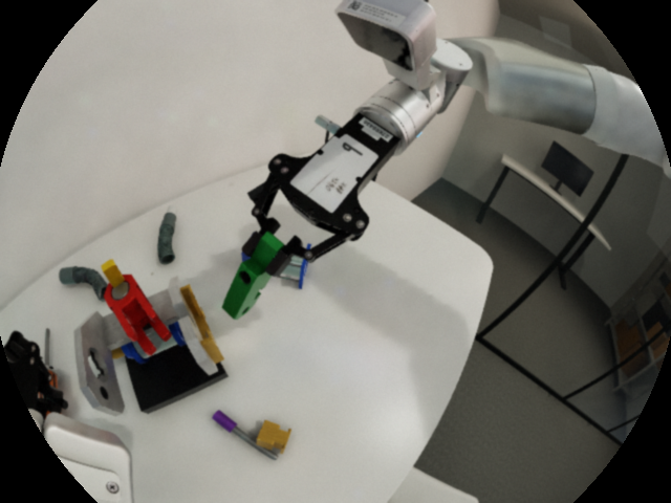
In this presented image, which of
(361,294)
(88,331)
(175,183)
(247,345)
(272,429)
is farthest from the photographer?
(175,183)

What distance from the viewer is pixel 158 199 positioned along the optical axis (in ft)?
1.30

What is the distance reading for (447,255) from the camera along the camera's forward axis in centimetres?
45.2

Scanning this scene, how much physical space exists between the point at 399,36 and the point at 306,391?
11.69 inches

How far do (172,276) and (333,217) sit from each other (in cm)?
27.8

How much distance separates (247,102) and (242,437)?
0.59 meters

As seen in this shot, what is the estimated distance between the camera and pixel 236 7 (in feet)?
0.82

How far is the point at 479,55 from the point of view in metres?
0.16

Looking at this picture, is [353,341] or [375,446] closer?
[375,446]

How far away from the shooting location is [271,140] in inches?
22.01

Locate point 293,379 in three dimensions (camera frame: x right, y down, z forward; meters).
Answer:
(-0.047, 0.143, 0.236)

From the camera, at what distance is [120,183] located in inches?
11.90

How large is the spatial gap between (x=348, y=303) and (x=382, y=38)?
0.993 feet

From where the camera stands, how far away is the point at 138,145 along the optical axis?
29.7 cm

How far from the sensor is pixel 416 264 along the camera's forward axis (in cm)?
41.3

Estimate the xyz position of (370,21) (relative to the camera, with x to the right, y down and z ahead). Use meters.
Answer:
(0.015, -0.097, 0.066)

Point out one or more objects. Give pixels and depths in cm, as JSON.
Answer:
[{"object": "dark grey ribbed pipe", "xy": [90, 278], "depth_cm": 22.0}, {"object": "green block", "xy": [238, 302], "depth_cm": 17.3}, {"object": "pin", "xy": [229, 427], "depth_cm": 17.2}, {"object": "yoke", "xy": [133, 318], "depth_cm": 14.5}]

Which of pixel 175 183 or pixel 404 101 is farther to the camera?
pixel 175 183
